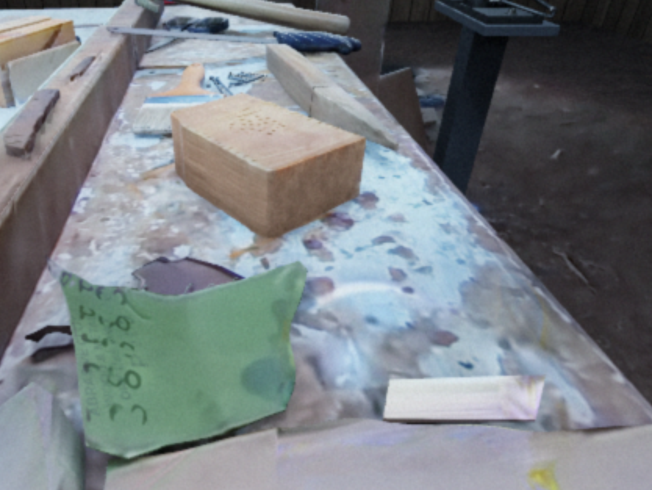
Which one's further back, pixel <35, 154> or the green sheet at <235, 349>? -> Pixel <35, 154>.
what is distance between the green sheet at <235, 349> and the orange wood block at <308, 168> -> 10.6 centimetres.
From this vantage point, how far off is pixel <265, 368>? -> 18.1 centimetres.
I'm wondering how far pixel <255, 442> is from pixel <35, 154>. -> 17.2 centimetres.
From this vantage point, how far off is the orange wood block at <308, 168>? -> 25.0 centimetres.
What's the range from the camera to pixel <324, 271>? -> 23.5 centimetres.
Estimate depth: pixel <121, 263>. -> 22.4 centimetres.
